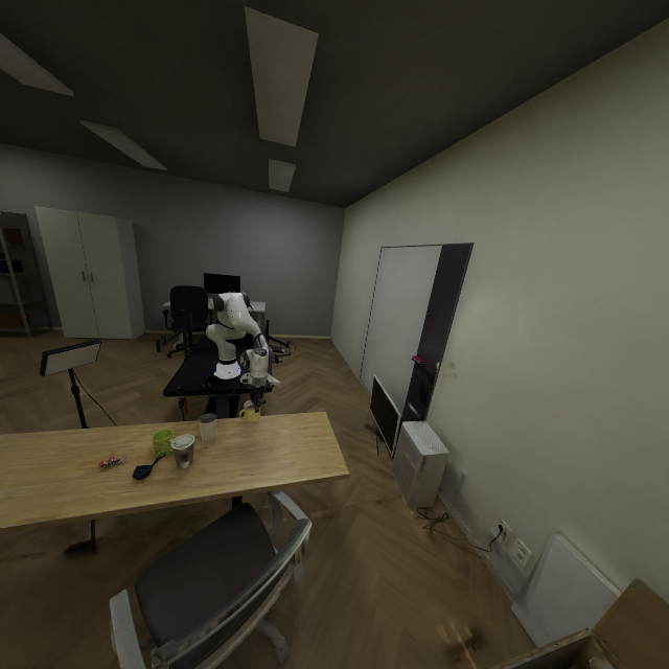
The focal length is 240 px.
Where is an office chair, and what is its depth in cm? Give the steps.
Position in the image: (215, 600)
Opposite edges: (134, 585), (302, 576)
Span in pixels = √((302 − 134)² + (585 − 576)²) = 168 px
Real span ≈ 62.0 cm
Distance from the camera = focal length × real span ÷ span in pixels = 240 × 62.0 ÷ 168 = 88.6 cm
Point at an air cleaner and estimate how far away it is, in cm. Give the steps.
Position in the image: (419, 479)
Opposite edges: (409, 507), (428, 425)
Span in pixels = √((428 − 409)² + (507 − 425)²) = 84 px
Real span ≈ 60.3 cm
Distance from the camera = focal length × real span ÷ span in pixels = 240 × 60.3 ÷ 84 = 172.3 cm
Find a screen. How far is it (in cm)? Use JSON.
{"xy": [389, 412], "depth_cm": 218.4}
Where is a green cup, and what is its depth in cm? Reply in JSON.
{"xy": [164, 437], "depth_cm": 122.0}
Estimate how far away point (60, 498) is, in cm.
93.1
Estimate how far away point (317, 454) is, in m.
1.29
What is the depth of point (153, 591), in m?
0.87
